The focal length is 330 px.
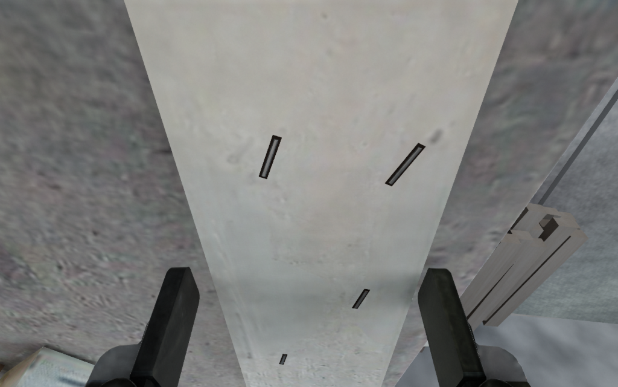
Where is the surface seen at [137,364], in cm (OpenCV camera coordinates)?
(-4.8, 4.8, 9.4)

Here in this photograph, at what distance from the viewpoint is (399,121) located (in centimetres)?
8.0

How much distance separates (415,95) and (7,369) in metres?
0.36

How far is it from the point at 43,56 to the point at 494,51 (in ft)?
0.43

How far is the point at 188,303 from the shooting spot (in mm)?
120

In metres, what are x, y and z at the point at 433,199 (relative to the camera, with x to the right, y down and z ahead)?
(0.036, 0.002, 0.096)

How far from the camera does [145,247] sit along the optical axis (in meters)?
0.17

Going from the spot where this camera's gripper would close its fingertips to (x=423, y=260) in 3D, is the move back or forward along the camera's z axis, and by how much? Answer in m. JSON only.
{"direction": "back", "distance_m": 0.022}

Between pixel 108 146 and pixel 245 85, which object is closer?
pixel 245 85

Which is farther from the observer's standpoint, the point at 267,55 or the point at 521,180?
the point at 521,180

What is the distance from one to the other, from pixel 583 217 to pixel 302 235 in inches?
71.11

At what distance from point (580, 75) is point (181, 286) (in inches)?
5.92

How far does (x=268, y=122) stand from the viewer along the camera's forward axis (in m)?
0.08

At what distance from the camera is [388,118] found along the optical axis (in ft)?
0.26

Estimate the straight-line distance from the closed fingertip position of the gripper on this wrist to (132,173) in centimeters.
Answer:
8.1

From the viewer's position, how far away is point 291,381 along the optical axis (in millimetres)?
182

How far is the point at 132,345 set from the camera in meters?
0.10

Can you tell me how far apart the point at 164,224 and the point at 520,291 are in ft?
5.86

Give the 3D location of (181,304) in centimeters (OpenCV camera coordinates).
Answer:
(-4.4, 3.8, 11.4)

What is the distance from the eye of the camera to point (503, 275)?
1.39 m

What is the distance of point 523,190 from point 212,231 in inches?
4.99

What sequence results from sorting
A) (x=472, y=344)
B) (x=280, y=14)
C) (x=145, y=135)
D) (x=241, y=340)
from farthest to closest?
(x=241, y=340), (x=145, y=135), (x=472, y=344), (x=280, y=14)

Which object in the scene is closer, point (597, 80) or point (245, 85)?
point (245, 85)

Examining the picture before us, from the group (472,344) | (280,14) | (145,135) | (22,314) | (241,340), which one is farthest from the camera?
(22,314)

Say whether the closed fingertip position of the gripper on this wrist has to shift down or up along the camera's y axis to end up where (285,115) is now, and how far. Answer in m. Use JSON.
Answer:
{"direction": "up", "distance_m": 0.043}

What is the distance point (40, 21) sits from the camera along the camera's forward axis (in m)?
0.10

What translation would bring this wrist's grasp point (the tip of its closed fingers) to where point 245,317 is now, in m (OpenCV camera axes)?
(-0.026, 0.028, 0.003)
